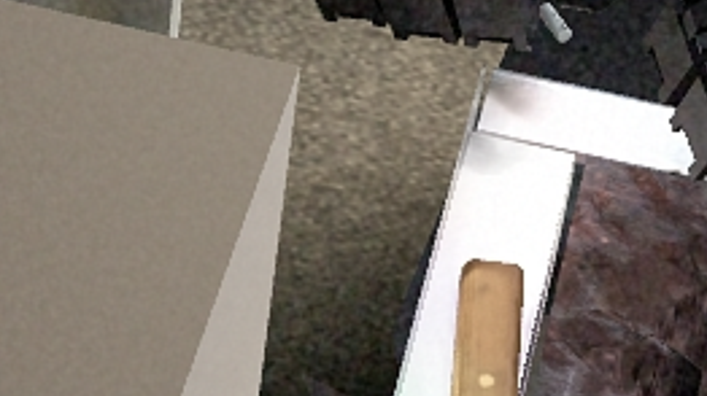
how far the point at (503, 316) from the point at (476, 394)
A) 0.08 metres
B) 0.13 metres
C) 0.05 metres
C)
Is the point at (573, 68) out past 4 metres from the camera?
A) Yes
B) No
B)
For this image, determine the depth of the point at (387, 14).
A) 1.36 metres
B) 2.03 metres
A)
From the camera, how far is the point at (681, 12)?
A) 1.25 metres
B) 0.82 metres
A)
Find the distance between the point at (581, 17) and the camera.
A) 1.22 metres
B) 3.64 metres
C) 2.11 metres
C)
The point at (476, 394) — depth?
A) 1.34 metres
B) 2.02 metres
A)
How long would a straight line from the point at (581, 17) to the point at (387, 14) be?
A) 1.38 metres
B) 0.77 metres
B)
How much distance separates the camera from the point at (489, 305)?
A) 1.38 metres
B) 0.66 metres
A)
